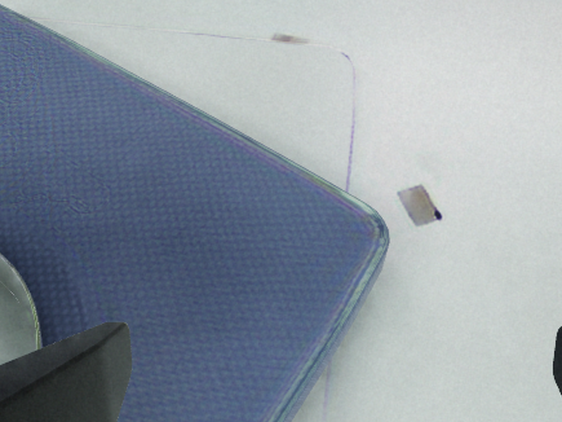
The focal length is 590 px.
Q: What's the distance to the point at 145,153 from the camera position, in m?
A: around 0.382 m
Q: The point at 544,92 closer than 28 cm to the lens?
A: no
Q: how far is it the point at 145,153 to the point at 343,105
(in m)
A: around 0.168 m
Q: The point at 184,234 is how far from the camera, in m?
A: around 0.346 m
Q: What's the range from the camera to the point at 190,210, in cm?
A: around 35.6 cm
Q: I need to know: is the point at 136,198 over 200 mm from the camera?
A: yes
